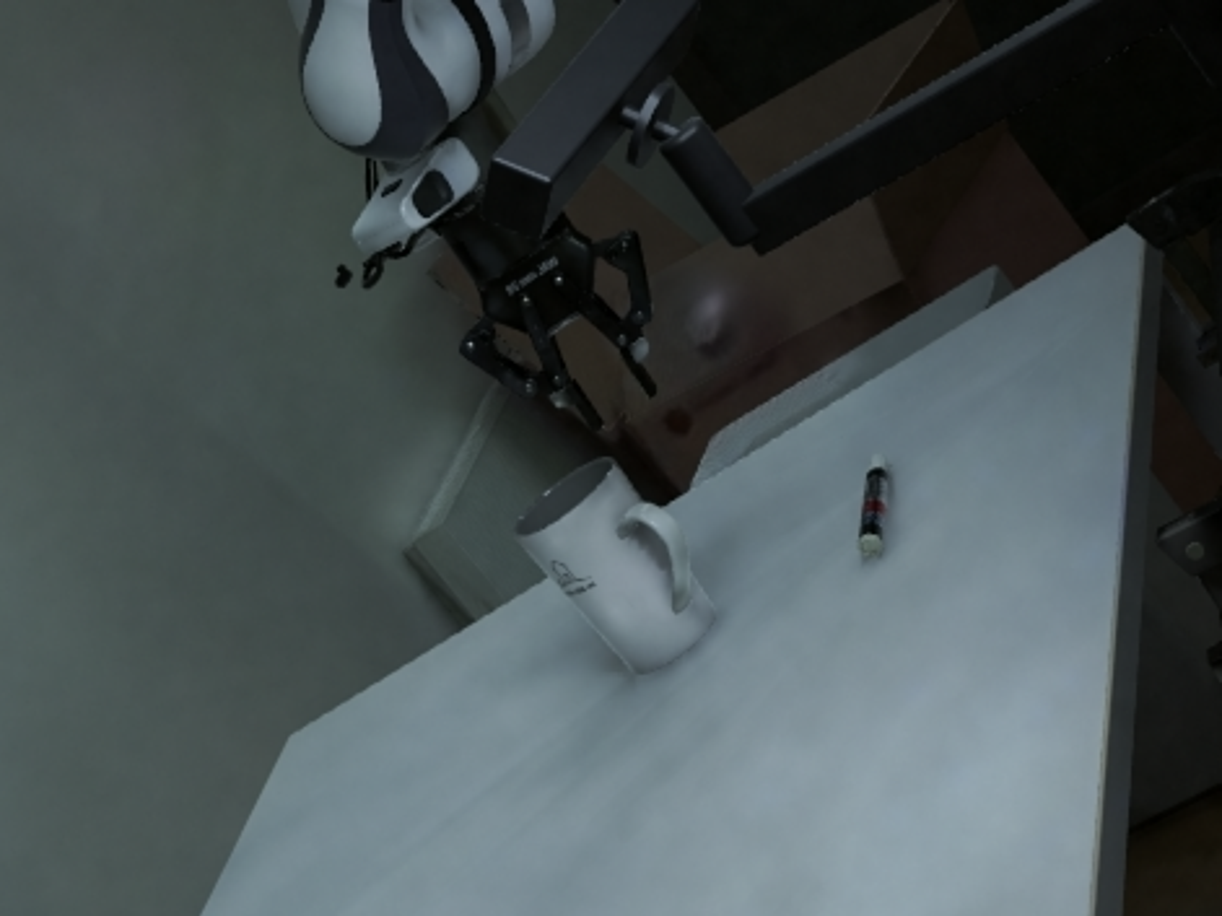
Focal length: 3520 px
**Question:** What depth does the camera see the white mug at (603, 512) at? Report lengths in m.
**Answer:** The distance between the lens and the white mug at (603, 512) is 2.32 m.

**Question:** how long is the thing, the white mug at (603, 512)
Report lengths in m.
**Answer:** The true length of the white mug at (603, 512), not its pixel size, is 0.15 m.

